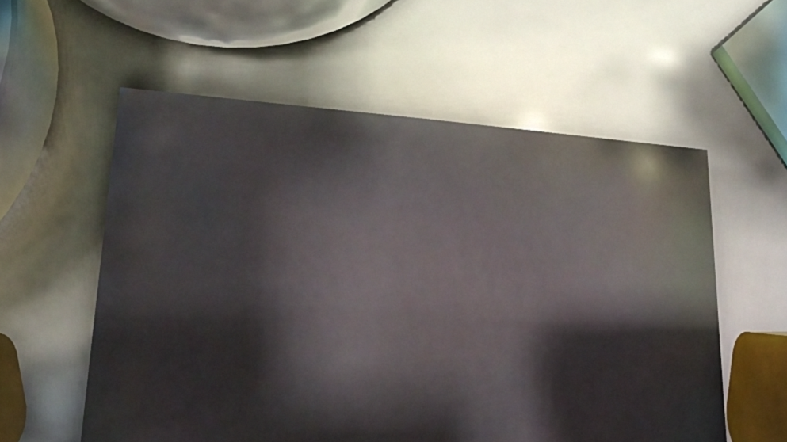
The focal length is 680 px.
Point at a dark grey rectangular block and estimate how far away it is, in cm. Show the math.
Position in the image: (284, 283)
Edge pixels: (91, 348), (719, 337)
Size in the image = sqrt((719 - 91)^2 + (348 - 337)^2) = 628 px
True size ≈ 9.0 cm
Depth = focal length * true size / size in the image = 680 * 9.0 / 628 = 9.7 cm
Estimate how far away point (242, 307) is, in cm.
9.4
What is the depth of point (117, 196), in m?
0.10
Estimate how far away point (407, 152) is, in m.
0.10
